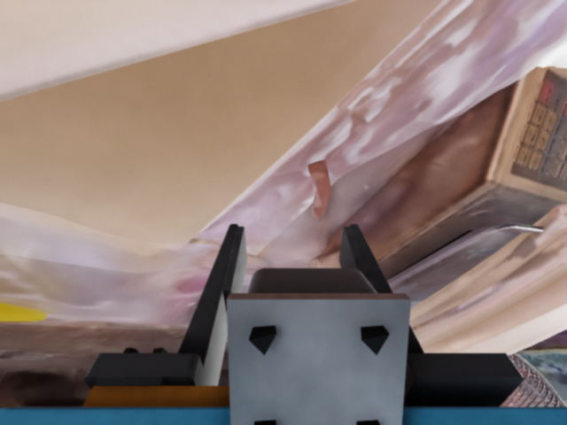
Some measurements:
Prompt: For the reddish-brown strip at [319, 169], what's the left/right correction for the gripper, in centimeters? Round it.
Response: right 3 cm

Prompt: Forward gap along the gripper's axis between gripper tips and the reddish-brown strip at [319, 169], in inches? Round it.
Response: 5 in

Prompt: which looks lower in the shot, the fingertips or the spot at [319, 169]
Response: the fingertips

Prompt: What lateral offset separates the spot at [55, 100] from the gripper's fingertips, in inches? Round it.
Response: left 6 in

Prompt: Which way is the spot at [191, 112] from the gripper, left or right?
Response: left

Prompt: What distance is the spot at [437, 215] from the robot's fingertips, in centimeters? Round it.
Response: 16 cm

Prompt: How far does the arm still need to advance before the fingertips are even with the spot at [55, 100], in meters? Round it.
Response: 0.07 m

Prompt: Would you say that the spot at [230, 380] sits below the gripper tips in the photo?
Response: yes

